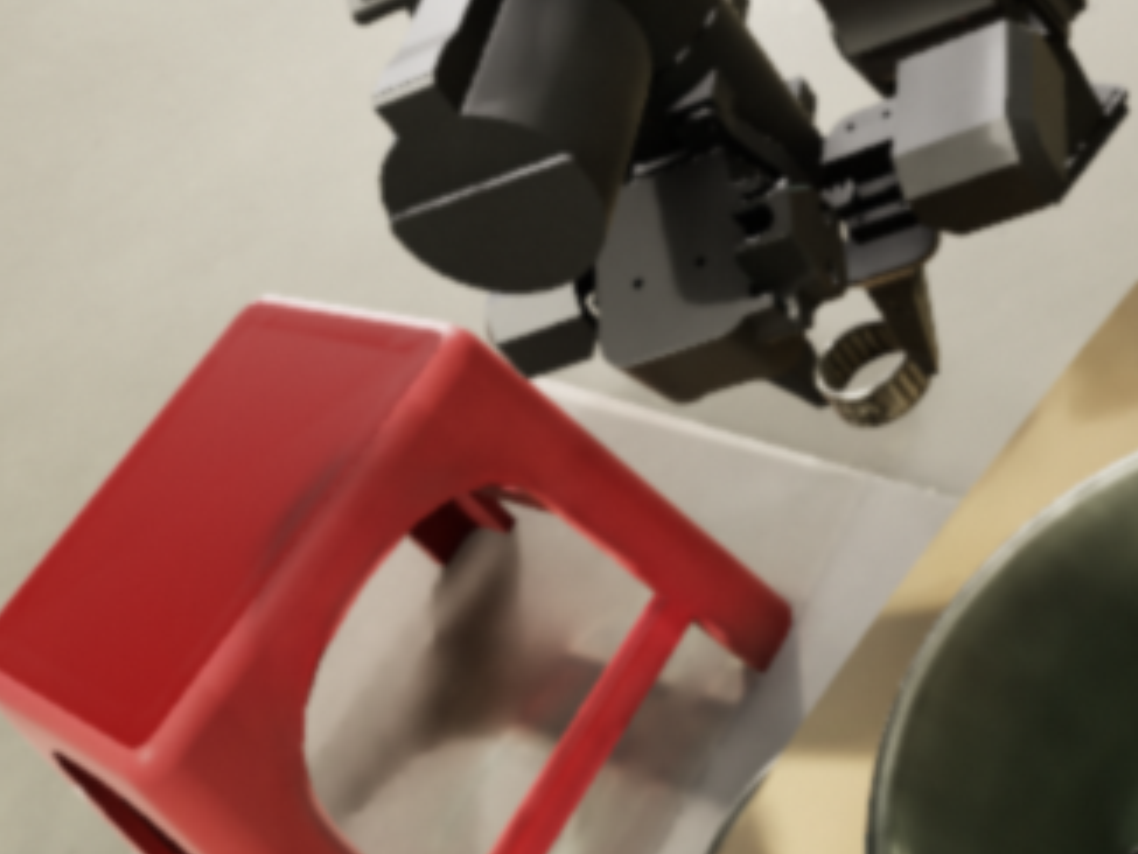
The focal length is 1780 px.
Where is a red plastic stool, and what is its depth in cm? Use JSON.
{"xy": [232, 540], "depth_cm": 84.0}
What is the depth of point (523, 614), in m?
1.08
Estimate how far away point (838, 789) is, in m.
0.53
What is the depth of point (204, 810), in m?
0.77
